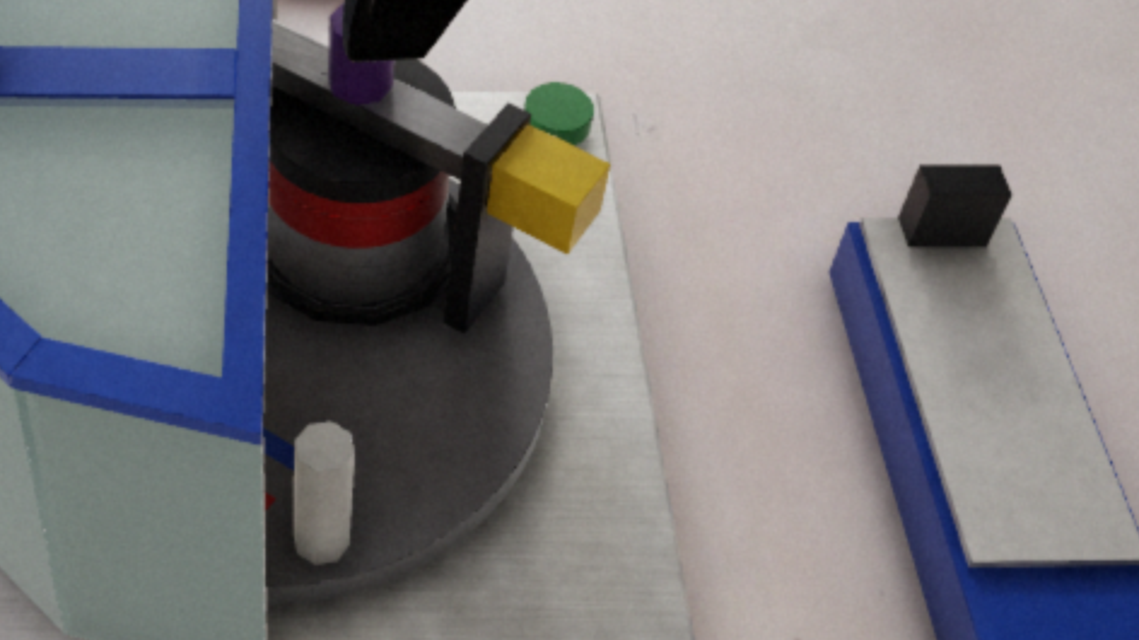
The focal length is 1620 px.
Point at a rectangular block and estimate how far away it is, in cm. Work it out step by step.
Position in the image: (1007, 621)
Edge pixels: (888, 477), (1092, 417)
Span in pixels = sqrt((1092 - 888)^2 + (477 - 417)^2) = 213 px
Actual span ≈ 5.6 cm
Depth = focal length * actual span / span in pixels = 1620 * 5.6 / 213 = 42.6 cm
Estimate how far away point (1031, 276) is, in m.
0.472
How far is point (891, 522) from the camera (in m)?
0.446
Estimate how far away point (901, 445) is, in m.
0.445
